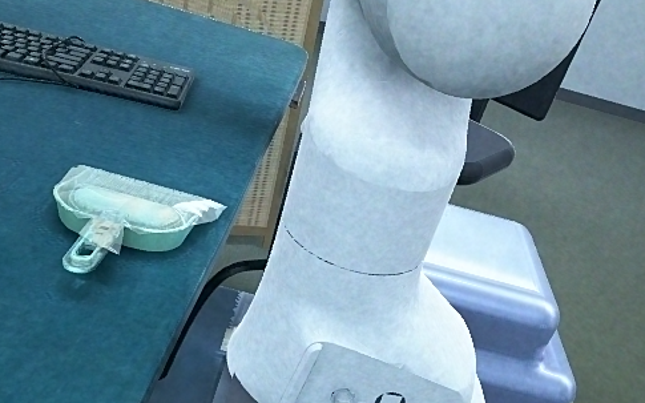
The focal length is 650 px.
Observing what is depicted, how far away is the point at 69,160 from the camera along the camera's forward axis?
74.7 cm

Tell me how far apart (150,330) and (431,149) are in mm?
290

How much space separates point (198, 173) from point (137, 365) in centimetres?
33.4

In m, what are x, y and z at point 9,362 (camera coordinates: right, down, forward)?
(-0.236, 0.121, 0.476)

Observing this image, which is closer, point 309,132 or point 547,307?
point 309,132

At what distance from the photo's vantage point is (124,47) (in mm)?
1102

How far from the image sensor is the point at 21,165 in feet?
2.336

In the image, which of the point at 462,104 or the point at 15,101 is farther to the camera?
the point at 15,101

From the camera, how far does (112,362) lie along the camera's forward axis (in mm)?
502

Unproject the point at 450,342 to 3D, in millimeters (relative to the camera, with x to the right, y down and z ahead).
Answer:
(96, 107, 486)

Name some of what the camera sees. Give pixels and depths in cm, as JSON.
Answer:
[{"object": "pale green dustpan", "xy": [101, 193], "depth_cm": 64.2}]

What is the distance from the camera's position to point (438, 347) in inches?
18.68

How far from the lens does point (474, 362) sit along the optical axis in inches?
19.90

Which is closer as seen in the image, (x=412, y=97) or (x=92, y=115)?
(x=412, y=97)

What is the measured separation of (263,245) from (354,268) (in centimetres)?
161.3

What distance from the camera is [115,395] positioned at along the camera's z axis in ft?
1.557

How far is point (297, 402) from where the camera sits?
47.3 centimetres

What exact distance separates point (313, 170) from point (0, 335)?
286 millimetres
